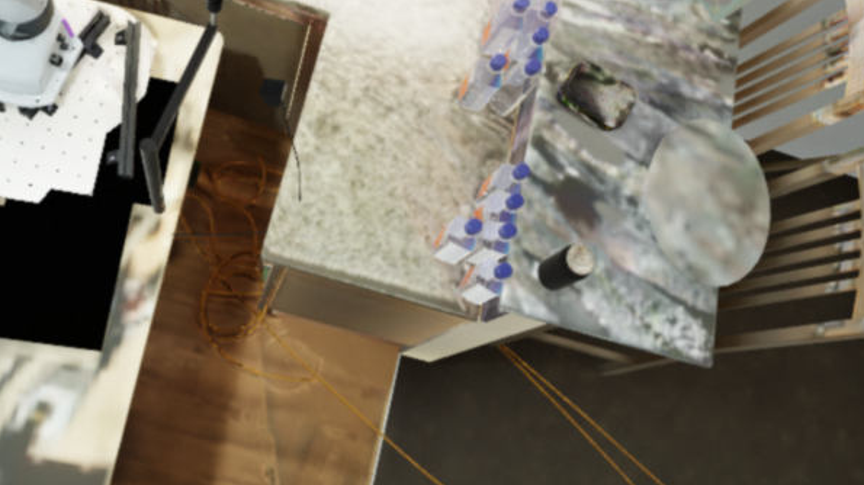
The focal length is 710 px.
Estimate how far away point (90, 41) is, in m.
1.459
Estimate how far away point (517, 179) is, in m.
1.402
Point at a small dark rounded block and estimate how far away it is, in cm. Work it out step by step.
Position in the image: (603, 89)
Edge pixels: (566, 76), (628, 115)
Size in pixels = √((628 − 566)² + (115 − 76)²) = 73 px
Real size ≈ 15.2 cm
Depth = focal length × real size ÷ size in pixels = 710 × 15.2 ÷ 73 = 147.8 cm
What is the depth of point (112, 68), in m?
1.483
